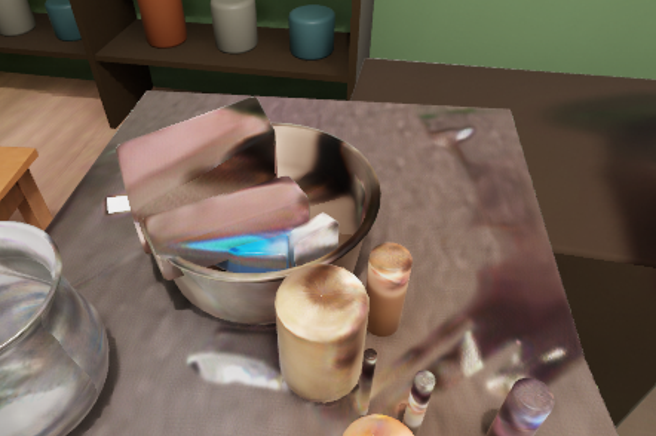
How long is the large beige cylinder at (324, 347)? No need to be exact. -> 10 centimetres
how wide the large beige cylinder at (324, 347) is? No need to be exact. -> 5 centimetres
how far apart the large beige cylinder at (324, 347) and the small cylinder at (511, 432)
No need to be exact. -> 12 centimetres
